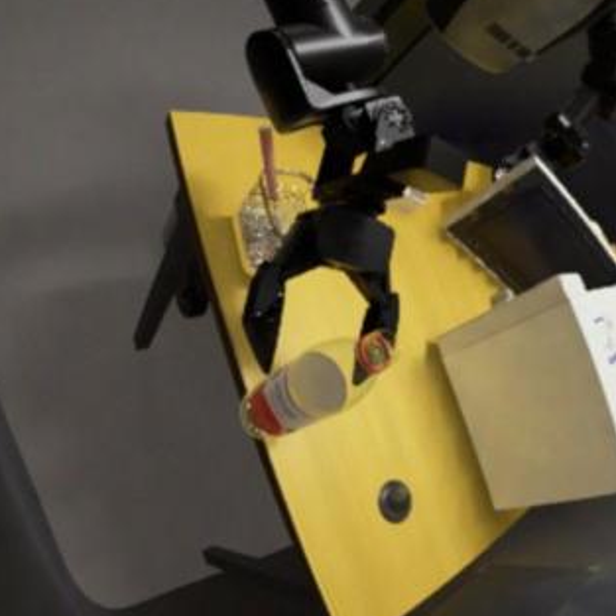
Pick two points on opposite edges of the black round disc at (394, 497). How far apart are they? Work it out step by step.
Real size ≈ 5.9 cm
Edges: (394, 480), (394, 523)
Size in pixels = 523 - 480 = 43 px
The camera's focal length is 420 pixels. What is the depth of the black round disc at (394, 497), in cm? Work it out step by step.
Depth = focal length × real size / size in pixels = 420 × 5.9 / 43 = 57.6 cm
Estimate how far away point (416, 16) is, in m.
0.679
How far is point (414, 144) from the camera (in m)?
0.267
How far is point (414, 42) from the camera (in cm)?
76.1
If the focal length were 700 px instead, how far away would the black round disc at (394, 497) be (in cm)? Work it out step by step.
Depth = focal length × real size / size in pixels = 700 × 5.9 / 43 = 96.0 cm
